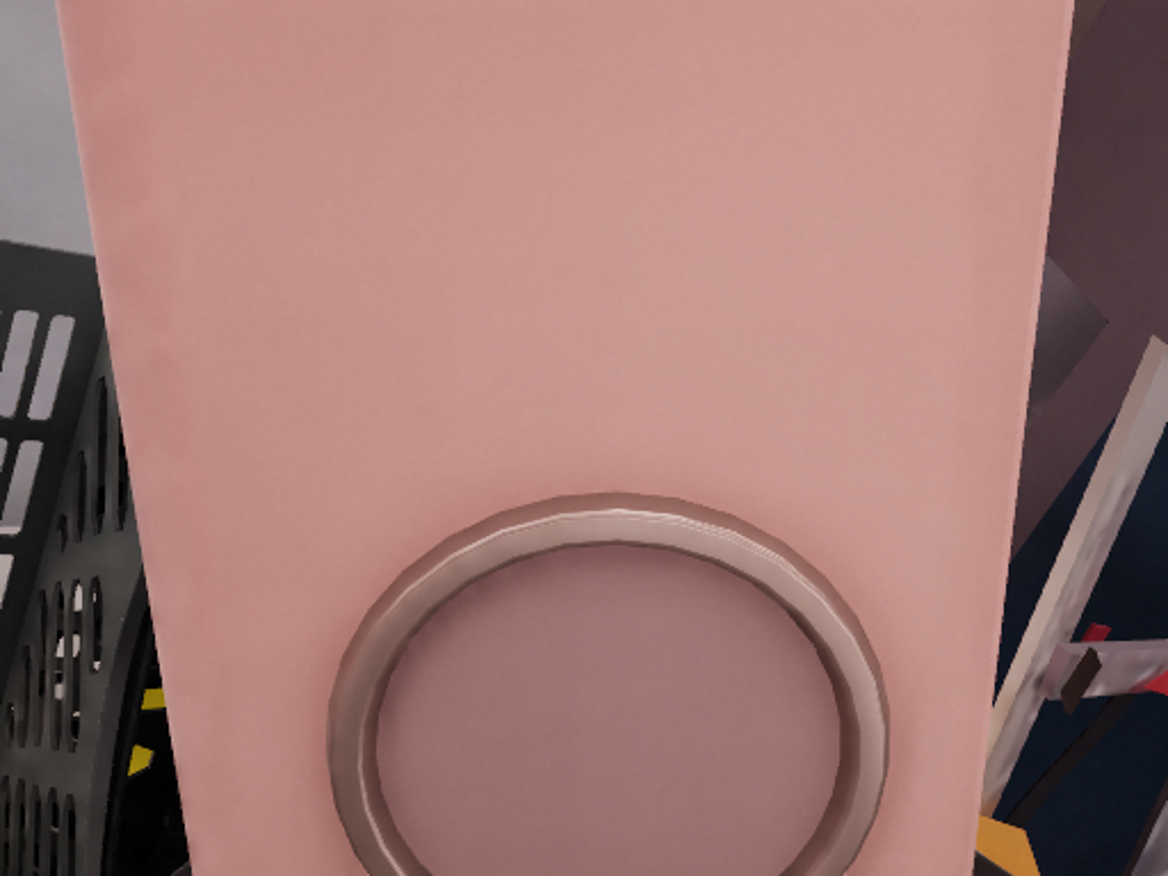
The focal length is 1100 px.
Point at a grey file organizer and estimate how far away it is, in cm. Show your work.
Location: (60, 457)
Edge pixels: (74, 250), (74, 800)
Size in pixels = 800 − 250 = 550 px
Physical size ≈ 19.2 cm
Distance from the camera = focal length × physical size / size in pixels = 1100 × 19.2 / 550 = 38.4 cm
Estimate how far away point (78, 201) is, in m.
0.63
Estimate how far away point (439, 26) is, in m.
0.04
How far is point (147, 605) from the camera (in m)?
0.36
